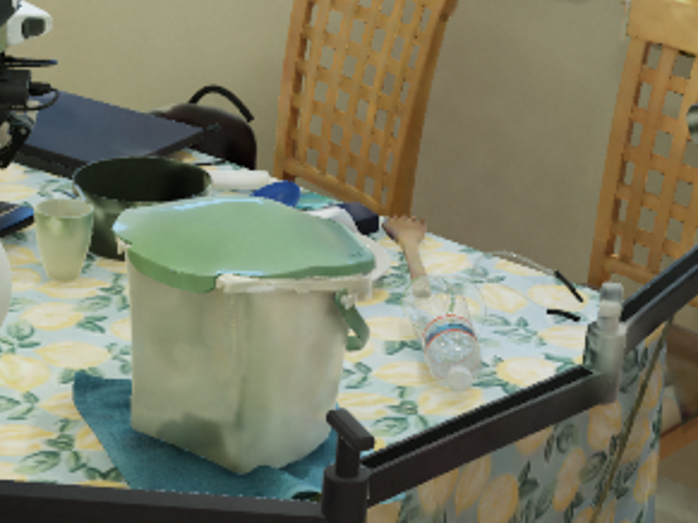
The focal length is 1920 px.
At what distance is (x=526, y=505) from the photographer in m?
2.29

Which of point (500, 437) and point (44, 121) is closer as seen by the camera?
point (500, 437)

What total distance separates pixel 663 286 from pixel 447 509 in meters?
0.91

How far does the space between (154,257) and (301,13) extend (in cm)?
161.9

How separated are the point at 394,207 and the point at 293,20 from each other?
1.385 ft

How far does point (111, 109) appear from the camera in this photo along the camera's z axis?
9.669 ft

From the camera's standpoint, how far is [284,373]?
6.433 ft

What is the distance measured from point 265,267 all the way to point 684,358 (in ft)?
4.25

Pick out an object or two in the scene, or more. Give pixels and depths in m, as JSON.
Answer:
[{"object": "cream bin", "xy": [245, 361], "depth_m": 1.940}, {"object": "clear plastic bottle", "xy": [456, 346], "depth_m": 2.200}]

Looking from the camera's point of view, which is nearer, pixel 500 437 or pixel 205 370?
pixel 500 437

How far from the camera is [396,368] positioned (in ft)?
7.44

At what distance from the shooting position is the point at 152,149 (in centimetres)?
279.4

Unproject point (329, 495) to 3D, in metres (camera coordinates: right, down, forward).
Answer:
(-0.011, 0.128, 1.053)

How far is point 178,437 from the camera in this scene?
2.04m

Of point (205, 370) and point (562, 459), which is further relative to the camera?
point (562, 459)

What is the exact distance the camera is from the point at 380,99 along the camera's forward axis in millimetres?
3366

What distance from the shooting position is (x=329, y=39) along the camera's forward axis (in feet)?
11.34

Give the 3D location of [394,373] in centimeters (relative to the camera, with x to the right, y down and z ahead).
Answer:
(5.3, 13.0, 225.6)
